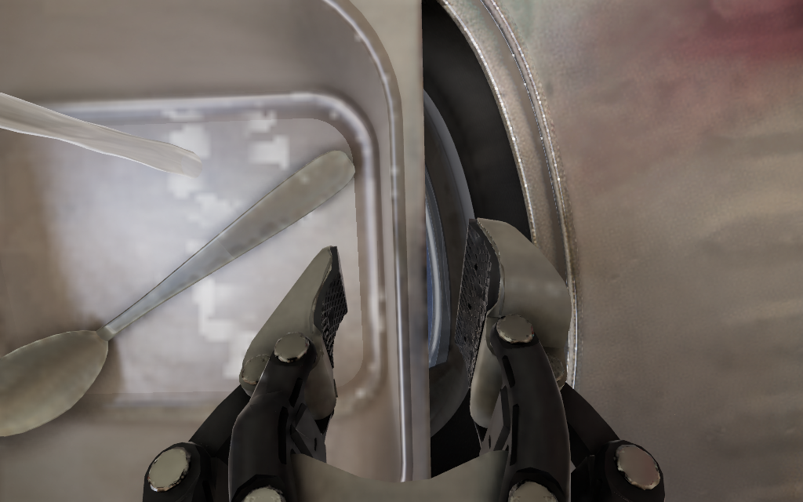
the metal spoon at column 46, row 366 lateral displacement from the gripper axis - 23.3 centimeters to the left
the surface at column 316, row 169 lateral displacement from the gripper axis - 5.2 centimeters to the left
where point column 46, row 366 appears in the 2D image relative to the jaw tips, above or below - below
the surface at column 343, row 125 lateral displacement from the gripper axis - 3.6 centimeters to the left
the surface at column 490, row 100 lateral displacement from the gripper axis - 3.5 centimeters to the right
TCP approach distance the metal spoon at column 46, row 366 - 2.0 centimeters
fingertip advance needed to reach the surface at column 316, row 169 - 9.7 centimeters
